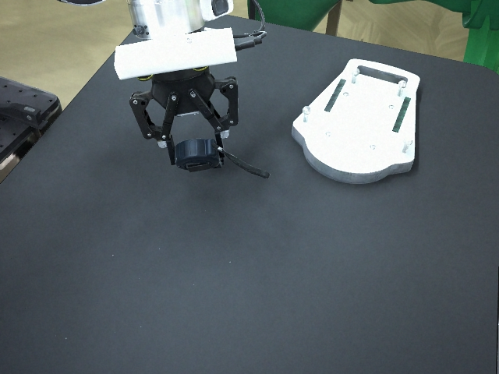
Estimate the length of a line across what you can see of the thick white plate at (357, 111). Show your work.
Actual size ≈ 18.3 cm
Edge pixels: (297, 117), (415, 125)
Size in pixels = √((415 − 297)² + (125 − 117)²) = 118 px
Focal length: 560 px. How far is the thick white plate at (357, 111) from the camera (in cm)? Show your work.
Distance from the camera = focal length × actual size / size in pixels = 560 × 18.3 / 118 = 86.8 cm
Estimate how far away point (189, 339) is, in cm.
64.2
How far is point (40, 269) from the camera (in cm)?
69.9
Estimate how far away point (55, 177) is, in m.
0.805
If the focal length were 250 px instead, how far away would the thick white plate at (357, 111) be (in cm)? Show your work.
Distance from the camera = focal length × actual size / size in pixels = 250 × 18.3 / 118 = 38.8 cm
